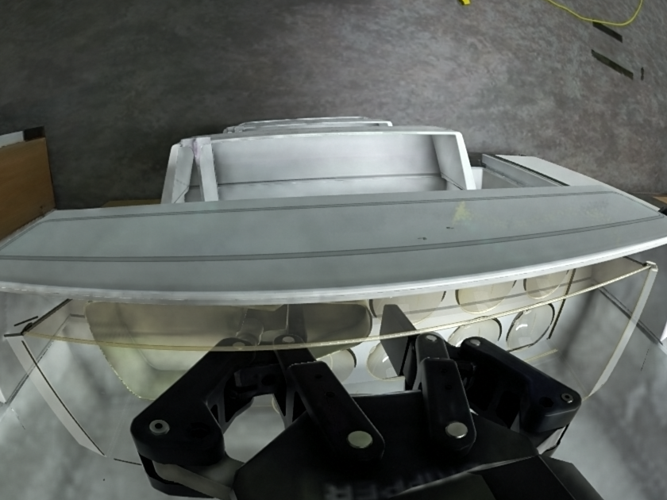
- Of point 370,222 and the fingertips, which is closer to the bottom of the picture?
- the fingertips
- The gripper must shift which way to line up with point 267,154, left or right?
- left
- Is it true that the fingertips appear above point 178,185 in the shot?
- no
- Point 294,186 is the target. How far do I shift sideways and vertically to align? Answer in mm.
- left 14 mm, up 46 mm
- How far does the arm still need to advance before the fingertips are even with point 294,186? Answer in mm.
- 351 mm
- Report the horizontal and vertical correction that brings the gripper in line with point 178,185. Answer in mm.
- left 177 mm, up 54 mm
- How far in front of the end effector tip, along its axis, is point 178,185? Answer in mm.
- 288 mm
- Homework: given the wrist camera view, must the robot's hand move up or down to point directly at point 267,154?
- up
